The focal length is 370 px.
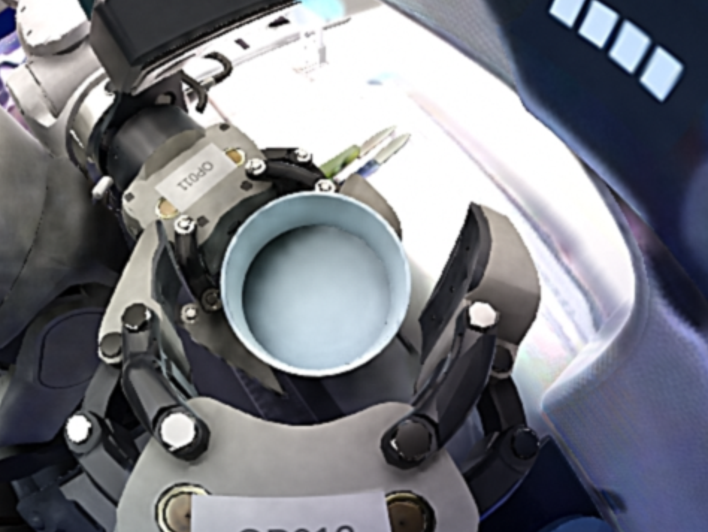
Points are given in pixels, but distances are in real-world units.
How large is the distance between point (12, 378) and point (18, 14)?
0.387 m

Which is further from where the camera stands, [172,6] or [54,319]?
[54,319]

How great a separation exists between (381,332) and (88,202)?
29.9 centimetres

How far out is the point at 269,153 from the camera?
0.175 metres

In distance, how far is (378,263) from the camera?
16.3 cm

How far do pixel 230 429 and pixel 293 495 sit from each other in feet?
0.058

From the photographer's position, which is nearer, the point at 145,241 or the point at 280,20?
the point at 145,241

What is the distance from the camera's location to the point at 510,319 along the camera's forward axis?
0.283 ft

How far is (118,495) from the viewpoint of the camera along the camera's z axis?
0.181ft

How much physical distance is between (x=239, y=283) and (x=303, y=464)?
0.328 ft

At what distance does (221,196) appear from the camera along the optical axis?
0.153 metres

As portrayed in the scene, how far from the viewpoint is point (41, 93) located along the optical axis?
0.476ft

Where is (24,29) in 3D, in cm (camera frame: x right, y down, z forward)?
(-21.7, -15.9, 13.5)

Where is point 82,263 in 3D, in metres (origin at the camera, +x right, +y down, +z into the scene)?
(-0.234, 0.001, 0.257)

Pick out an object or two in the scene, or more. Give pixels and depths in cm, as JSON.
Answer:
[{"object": "light blue round container", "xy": [326, 290], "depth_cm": 15.7}]

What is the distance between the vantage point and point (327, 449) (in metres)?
0.064

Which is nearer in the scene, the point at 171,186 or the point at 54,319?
the point at 171,186

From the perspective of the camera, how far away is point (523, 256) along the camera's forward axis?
0.085m
